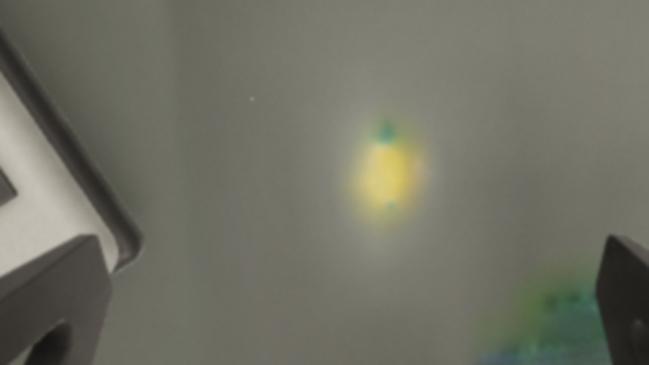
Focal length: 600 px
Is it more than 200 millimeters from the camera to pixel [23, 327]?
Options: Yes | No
No
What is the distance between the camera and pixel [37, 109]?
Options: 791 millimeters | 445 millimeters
791 millimeters
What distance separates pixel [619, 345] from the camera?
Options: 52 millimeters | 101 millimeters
101 millimeters
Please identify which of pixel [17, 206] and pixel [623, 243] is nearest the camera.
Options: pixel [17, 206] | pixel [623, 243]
pixel [623, 243]
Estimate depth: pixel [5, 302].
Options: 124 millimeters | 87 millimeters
87 millimeters
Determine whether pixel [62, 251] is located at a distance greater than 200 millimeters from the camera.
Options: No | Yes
No
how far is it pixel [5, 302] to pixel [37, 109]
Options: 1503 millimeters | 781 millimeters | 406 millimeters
781 millimeters
